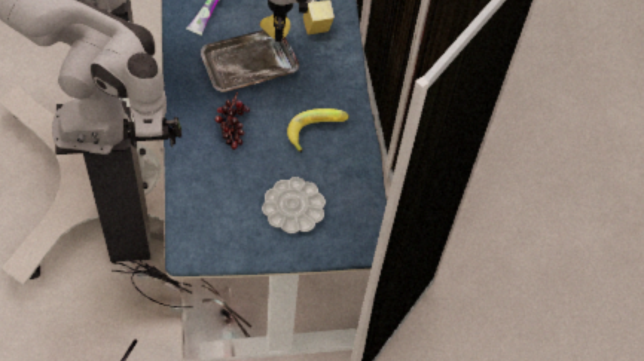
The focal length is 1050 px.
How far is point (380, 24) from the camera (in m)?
3.73
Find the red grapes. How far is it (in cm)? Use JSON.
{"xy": [229, 113], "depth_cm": 306.1}
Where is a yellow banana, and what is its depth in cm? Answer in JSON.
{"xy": [292, 132], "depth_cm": 305.6}
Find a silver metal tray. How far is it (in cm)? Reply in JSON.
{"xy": [234, 73], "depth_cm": 317.6}
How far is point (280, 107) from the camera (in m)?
3.13
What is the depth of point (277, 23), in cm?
310.3
